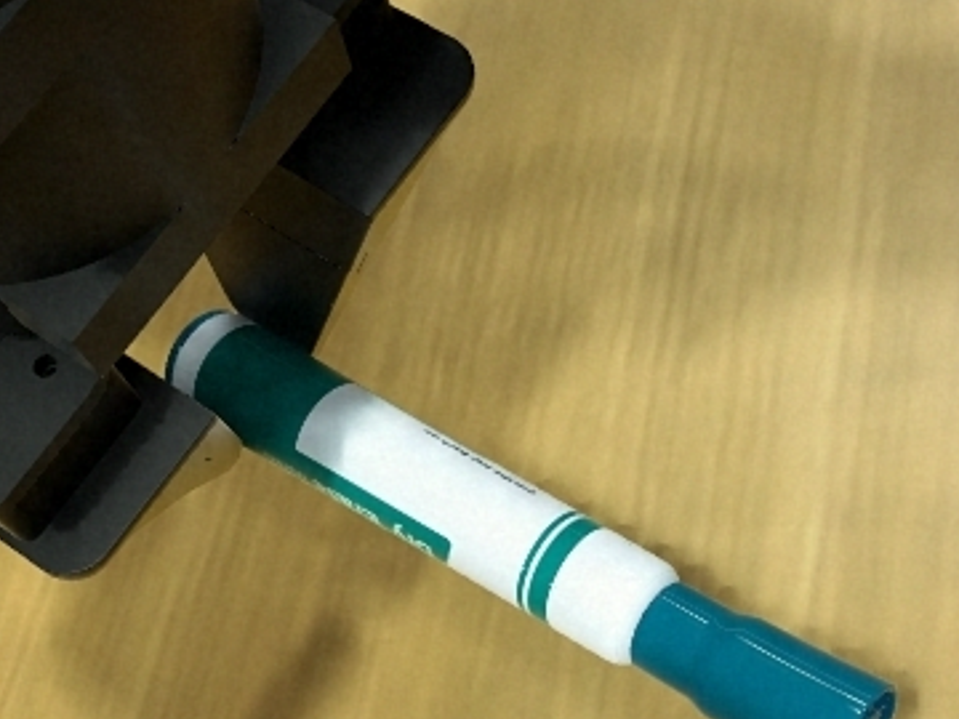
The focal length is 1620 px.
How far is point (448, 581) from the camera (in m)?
0.313
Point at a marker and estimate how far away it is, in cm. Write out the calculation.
Pixel: (475, 523)
Edge pixels: (387, 529), (443, 434)
Apparent span = √((443 - 387)² + (529 - 434)²) = 110 px
Real span ≈ 1.7 cm
Distance from the camera = focal length × real span / apparent span = 1620 × 1.7 / 110 = 25.0 cm
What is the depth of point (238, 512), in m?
0.340
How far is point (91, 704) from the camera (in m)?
0.330
